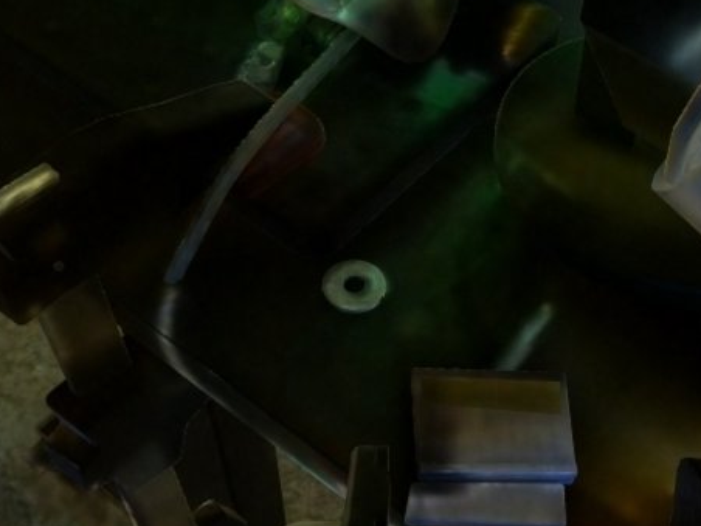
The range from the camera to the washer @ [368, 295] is 24.4 cm.
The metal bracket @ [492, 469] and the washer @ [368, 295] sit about 6.5 cm from each other.
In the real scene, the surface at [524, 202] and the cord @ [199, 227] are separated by 9.7 cm, point to point.
